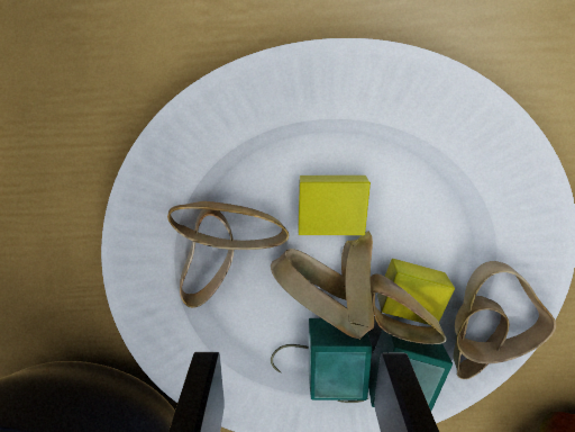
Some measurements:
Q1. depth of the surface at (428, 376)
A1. 7.2 inches.

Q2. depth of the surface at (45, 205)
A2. 7.4 inches.

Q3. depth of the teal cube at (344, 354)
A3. 7.5 inches.

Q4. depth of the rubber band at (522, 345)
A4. 7.1 inches.

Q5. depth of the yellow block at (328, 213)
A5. 6.8 inches.

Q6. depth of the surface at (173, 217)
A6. 6.8 inches.

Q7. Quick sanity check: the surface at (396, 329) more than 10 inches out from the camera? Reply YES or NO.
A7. NO.

